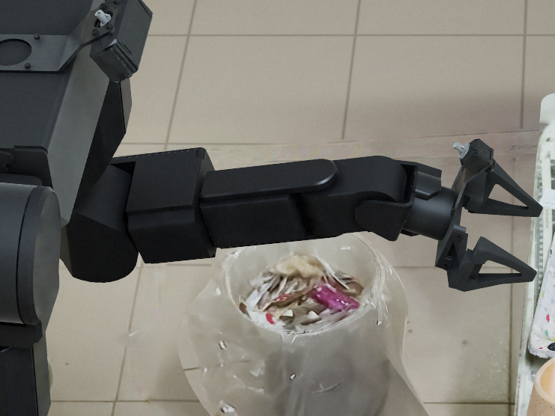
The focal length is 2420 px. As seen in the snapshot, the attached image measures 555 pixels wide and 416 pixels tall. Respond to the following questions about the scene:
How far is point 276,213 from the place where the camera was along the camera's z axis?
8.438 ft

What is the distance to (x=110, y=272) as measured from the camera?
8.706ft

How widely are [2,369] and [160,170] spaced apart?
54.4 cm

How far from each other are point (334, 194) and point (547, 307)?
0.28 m

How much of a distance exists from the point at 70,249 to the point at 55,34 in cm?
45.8

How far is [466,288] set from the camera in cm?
254.5

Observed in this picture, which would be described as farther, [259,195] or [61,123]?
[259,195]

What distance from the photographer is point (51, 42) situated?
7.250 feet

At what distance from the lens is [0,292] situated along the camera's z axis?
2.05 m

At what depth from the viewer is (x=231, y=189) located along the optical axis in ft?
8.45

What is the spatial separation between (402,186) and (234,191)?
178mm

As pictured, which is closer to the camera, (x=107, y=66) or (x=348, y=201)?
(x=107, y=66)

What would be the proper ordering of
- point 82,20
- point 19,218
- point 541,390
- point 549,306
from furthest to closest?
point 549,306
point 541,390
point 82,20
point 19,218

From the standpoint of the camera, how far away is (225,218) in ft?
8.49

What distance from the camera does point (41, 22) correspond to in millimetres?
2239

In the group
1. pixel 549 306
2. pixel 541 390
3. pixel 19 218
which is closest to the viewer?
pixel 19 218

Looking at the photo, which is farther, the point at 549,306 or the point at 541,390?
the point at 549,306

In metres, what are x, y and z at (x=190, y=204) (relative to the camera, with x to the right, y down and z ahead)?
(-0.093, -0.004, 2.575)

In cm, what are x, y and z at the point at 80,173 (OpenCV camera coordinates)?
(-18.2, -3.2, 223.5)

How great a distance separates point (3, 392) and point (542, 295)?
2.371 ft

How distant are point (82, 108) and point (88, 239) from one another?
403 millimetres

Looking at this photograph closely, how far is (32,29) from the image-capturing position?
87.86 inches

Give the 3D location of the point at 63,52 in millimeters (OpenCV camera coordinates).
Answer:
(-195, -142, 2197)
